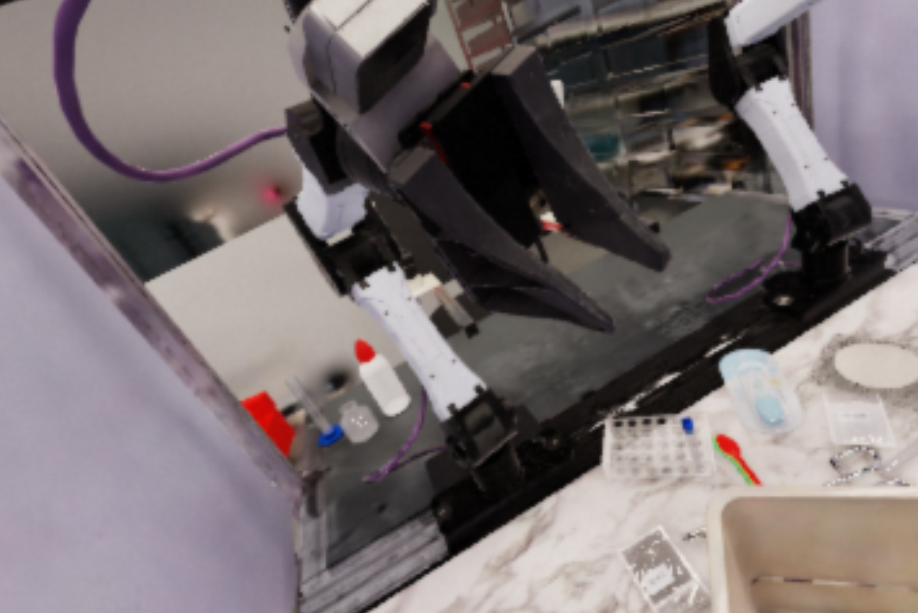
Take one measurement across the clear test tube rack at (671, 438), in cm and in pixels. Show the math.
Physical span ≈ 13.0 cm
Edge pixels: (602, 451), (710, 443)
Apparent span = sqrt((710 - 602)^2 + (451 - 443)^2) = 108 px
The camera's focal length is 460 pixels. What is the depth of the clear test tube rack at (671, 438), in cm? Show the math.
Depth = focal length * physical span / apparent span = 460 * 13.0 / 108 = 55.4 cm
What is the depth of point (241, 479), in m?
0.668
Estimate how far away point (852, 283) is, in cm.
71.9
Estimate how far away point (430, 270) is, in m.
1.904
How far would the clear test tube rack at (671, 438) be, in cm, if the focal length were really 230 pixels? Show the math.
Depth = focal length * physical span / apparent span = 230 * 13.0 / 108 = 27.7 cm
